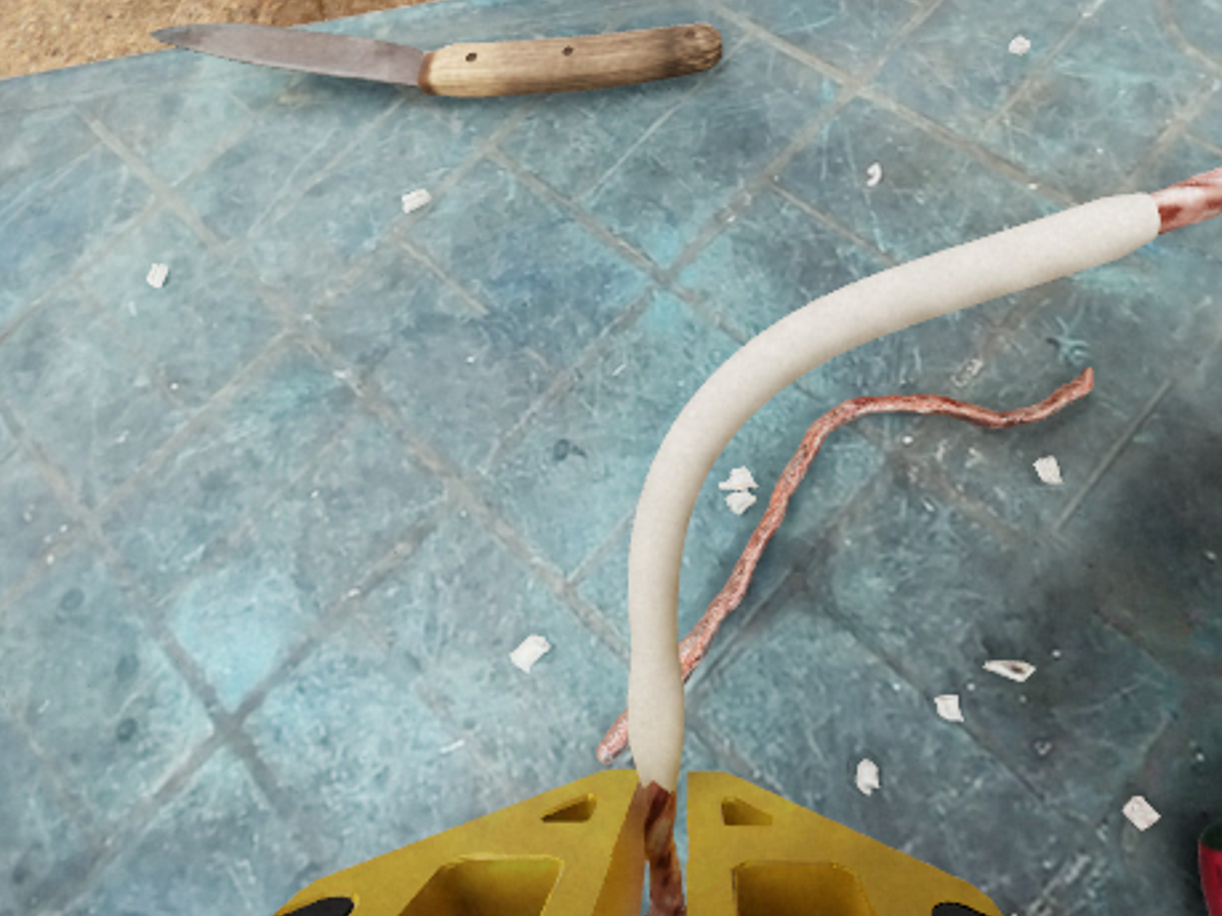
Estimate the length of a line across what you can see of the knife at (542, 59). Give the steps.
Real span ≈ 17.6 cm
Opposite edges: (229, 59), (718, 59)
Span in the image = 718 - 229 = 489 px
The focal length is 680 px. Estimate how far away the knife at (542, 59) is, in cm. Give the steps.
Depth = focal length * real span / span in the image = 680 * 17.6 / 489 = 24.5 cm
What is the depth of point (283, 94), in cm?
26.7
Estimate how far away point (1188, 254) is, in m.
0.195
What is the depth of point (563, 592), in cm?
19.0
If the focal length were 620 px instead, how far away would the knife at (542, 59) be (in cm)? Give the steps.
Depth = focal length * real span / span in the image = 620 * 17.6 / 489 = 22.3 cm
